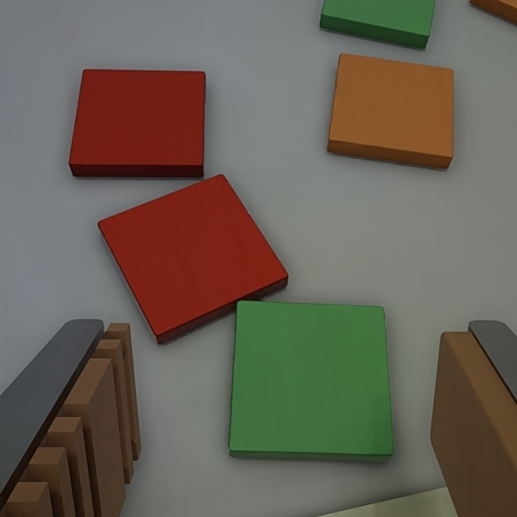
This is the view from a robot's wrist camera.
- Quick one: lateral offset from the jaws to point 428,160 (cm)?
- 3 centimeters to the right.
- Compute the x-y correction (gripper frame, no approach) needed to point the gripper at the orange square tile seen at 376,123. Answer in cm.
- 2 centimeters to the right, 2 centimeters up.
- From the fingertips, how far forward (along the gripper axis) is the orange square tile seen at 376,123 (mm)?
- About 69 millimeters.
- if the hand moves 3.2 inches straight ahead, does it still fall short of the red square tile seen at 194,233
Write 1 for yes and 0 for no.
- 0
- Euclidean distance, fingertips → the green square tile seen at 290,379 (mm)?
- About 29 millimeters.
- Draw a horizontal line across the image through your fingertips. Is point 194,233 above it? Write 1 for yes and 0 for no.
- 1.
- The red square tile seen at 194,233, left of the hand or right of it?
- Left.
